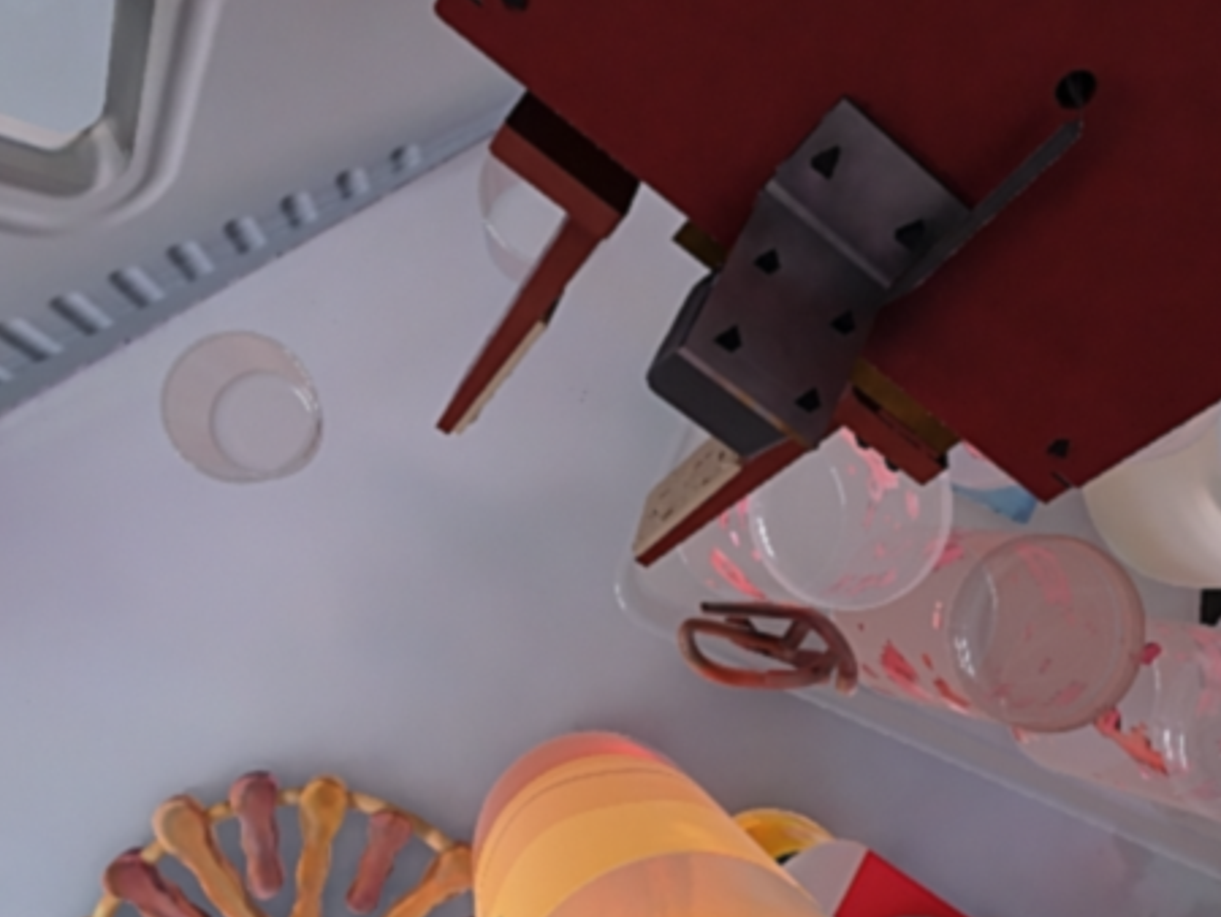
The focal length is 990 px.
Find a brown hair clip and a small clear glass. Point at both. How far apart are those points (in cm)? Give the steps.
Brown hair clip: at (839, 649), depth ≈ 33.7 cm
Small clear glass: at (221, 400), depth ≈ 33.5 cm
Gap across the image ≈ 22.6 cm
Depth gap = 33.7 − 33.5 = 0.2 cm
Total distance = √(gap across the image² + depth gap²) = √(22.6² + 0.2²) = 22.6 cm
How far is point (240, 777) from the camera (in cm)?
34.6
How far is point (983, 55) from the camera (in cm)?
14.1
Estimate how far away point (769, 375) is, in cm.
15.2
